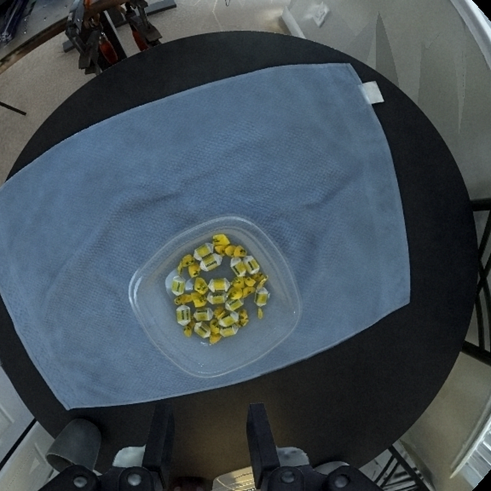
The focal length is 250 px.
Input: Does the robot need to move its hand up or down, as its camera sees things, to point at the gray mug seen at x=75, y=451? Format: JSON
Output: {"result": "down"}
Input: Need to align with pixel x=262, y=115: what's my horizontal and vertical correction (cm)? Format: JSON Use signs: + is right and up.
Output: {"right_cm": 6.6, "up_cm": 21.8}
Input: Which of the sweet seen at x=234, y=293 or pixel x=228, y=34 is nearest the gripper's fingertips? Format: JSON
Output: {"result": "sweet seen at x=234, y=293"}
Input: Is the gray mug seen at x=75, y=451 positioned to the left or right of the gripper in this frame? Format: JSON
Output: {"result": "left"}
